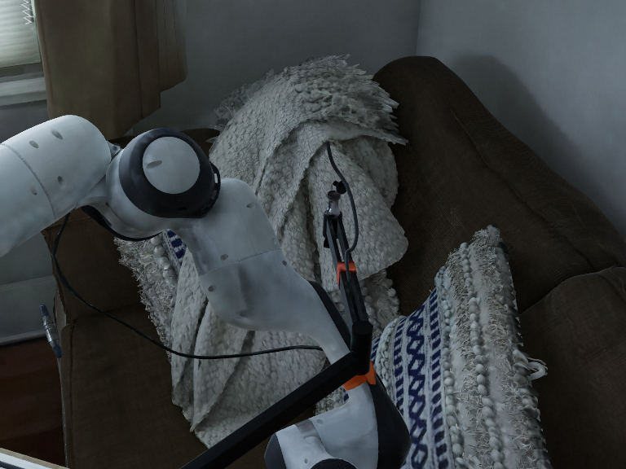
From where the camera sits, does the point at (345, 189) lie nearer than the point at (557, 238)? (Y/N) Y
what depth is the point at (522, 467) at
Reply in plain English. Looking through the camera, the point at (522, 467) is about 1.3 m away.
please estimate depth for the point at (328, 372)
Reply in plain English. Measured from the camera, the point at (328, 372) is 1.0 m away.
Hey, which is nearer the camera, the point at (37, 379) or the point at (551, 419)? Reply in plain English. Of the point at (37, 379) and the point at (551, 419), nearest the camera position is the point at (551, 419).
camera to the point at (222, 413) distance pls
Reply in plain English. From the lens, the point at (222, 413) is about 1.8 m away.
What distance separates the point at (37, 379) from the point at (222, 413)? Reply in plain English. The 3D distance between the point at (37, 379) and the point at (222, 413) comes to 0.9 m.
